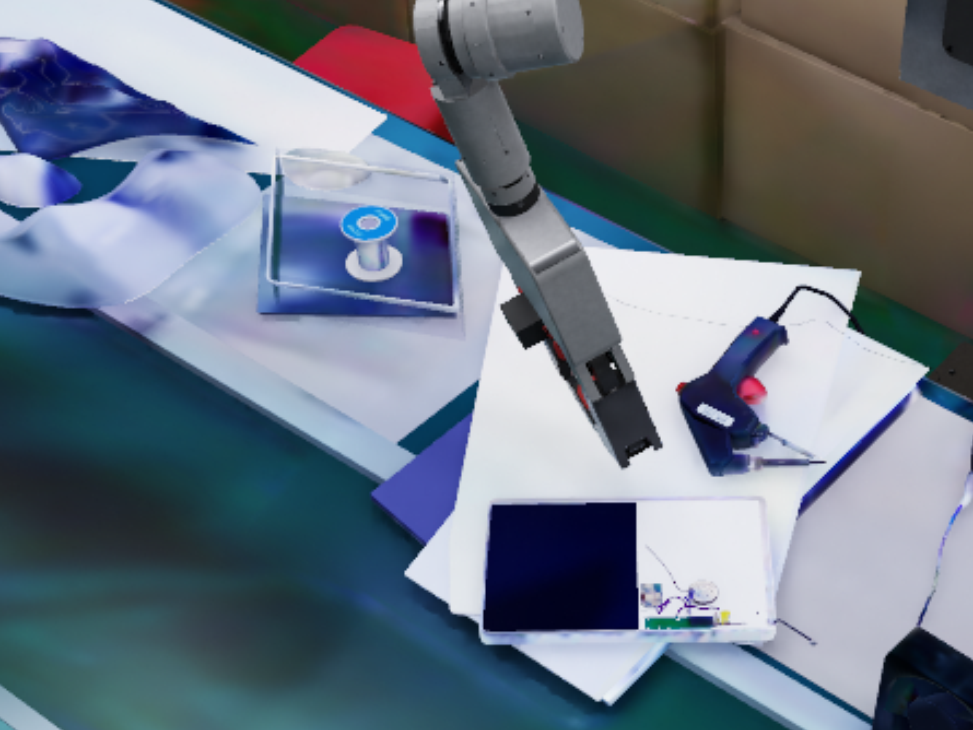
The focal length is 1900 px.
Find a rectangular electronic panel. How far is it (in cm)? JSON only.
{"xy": [602, 556], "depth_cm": 165.3}
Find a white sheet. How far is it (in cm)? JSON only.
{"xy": [875, 377], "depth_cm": 184.6}
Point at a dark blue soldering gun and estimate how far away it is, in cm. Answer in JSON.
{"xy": [722, 405], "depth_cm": 176.7}
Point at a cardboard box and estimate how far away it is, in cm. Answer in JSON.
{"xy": [814, 125], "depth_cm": 297.5}
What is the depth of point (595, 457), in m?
1.75
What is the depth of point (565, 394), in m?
1.81
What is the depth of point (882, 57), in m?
2.83
